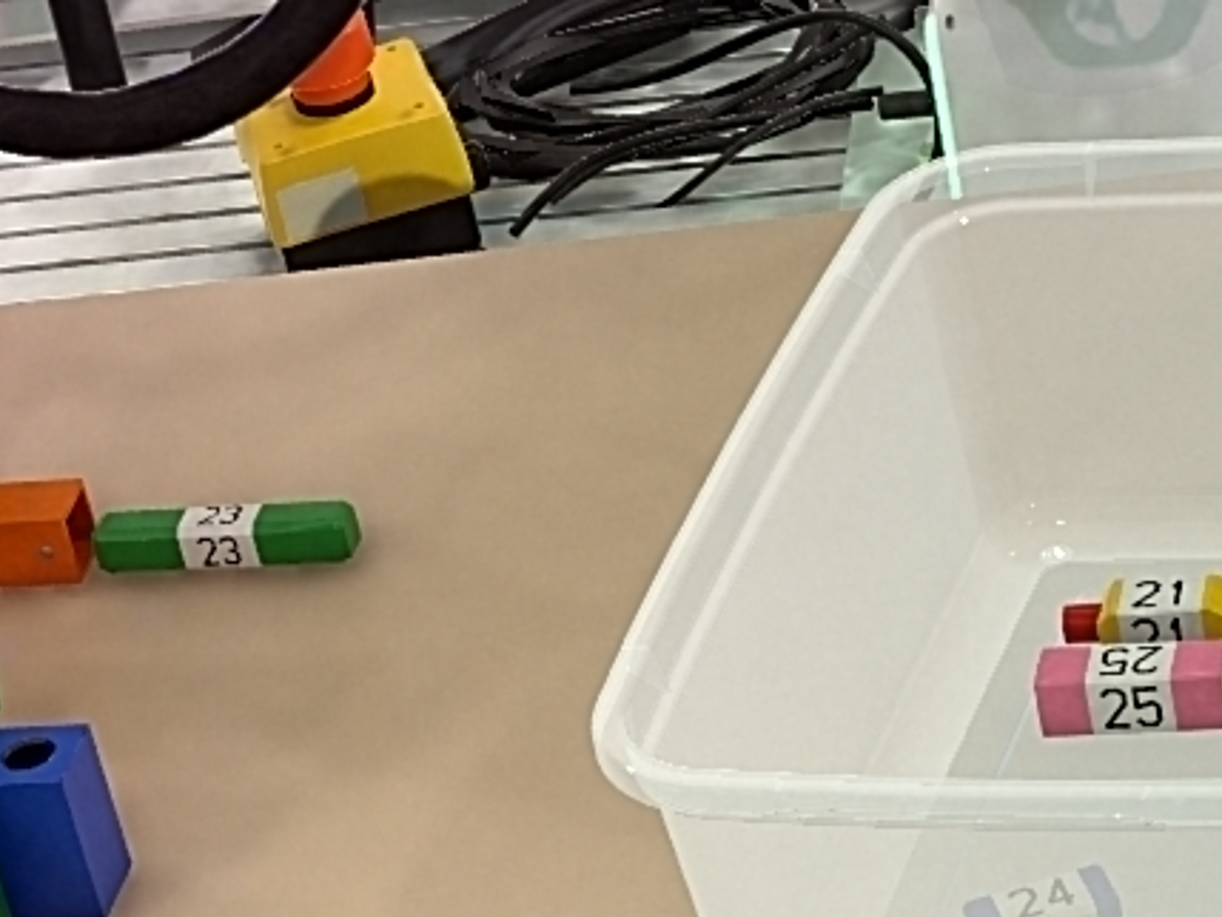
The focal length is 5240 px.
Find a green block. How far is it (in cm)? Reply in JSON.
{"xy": [172, 539], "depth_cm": 161.4}
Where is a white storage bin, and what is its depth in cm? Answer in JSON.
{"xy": [927, 542], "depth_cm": 151.2}
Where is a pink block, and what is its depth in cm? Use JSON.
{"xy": [1132, 684], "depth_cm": 146.4}
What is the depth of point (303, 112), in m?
2.035
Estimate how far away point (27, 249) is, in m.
2.114
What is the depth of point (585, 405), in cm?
167.5
